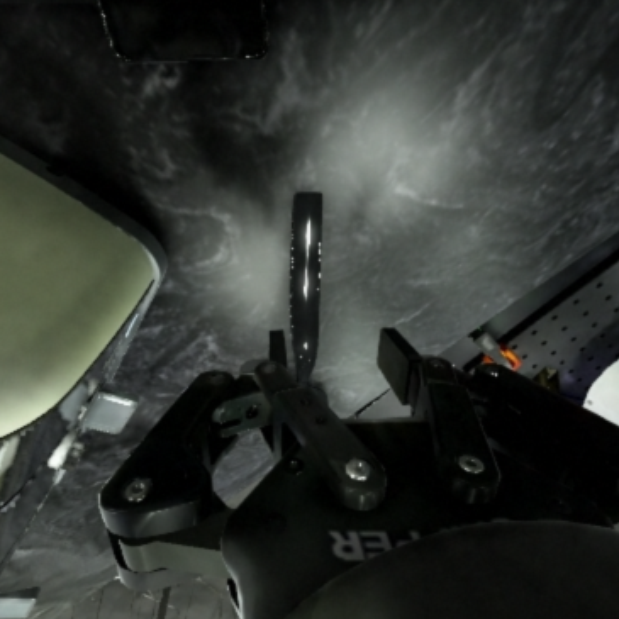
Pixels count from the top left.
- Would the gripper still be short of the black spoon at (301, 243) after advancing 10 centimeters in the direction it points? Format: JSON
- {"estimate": false}
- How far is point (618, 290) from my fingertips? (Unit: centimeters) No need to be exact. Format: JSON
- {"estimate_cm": 39}
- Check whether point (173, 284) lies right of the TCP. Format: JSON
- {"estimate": false}
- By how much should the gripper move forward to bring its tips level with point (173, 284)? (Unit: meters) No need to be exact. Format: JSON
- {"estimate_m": 0.08}
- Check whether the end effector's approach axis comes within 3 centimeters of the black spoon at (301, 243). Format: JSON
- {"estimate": false}
